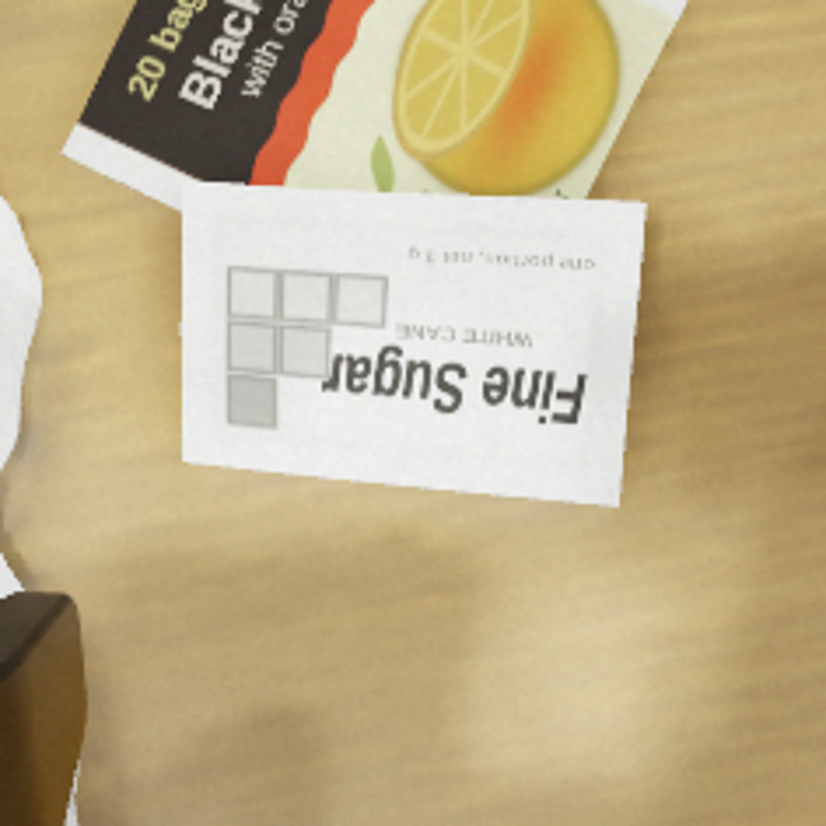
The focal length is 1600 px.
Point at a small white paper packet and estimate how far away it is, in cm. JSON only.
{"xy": [376, 376], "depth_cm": 19.6}
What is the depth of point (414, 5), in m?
0.20
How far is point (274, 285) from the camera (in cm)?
19.7
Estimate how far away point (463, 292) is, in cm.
19.6
